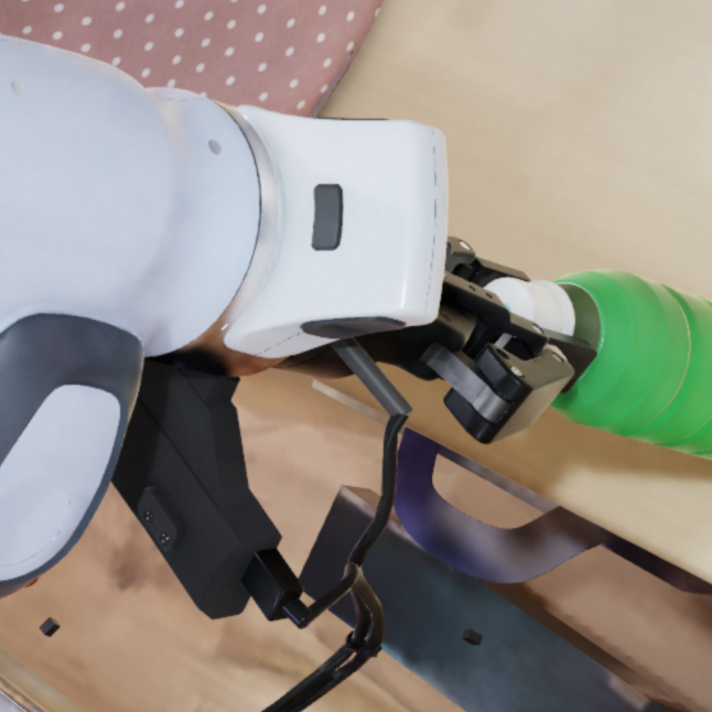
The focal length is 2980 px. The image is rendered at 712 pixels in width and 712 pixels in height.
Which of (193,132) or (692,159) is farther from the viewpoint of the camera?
(692,159)

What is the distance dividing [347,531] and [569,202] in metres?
0.566

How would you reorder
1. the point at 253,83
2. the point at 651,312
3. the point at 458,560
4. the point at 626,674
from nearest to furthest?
the point at 651,312 → the point at 253,83 → the point at 458,560 → the point at 626,674

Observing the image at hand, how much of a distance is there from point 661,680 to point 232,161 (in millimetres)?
997

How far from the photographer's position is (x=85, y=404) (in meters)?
0.897

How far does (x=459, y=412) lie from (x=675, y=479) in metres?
0.333

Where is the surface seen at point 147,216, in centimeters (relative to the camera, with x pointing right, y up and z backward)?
(-6.3, 4.2, -89.4)

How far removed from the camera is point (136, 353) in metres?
0.915

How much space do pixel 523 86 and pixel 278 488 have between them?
27.70 inches

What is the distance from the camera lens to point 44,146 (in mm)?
862

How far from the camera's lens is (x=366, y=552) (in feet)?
3.311

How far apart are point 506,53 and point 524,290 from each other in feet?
1.156

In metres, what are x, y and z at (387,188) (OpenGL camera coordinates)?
(0.010, 0.052, -0.933)

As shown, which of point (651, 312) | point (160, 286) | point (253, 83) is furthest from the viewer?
point (253, 83)

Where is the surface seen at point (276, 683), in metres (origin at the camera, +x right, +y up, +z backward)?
(-0.055, -0.227, -2.063)

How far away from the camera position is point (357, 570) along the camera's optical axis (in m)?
0.999

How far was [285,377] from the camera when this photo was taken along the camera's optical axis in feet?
6.866

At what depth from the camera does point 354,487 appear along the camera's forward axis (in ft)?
6.382

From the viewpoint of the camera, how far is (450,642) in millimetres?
1865

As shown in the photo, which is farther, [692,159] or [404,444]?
[404,444]

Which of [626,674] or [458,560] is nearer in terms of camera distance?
[458,560]

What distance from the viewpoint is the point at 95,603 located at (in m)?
2.182

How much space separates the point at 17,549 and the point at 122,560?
4.145 feet
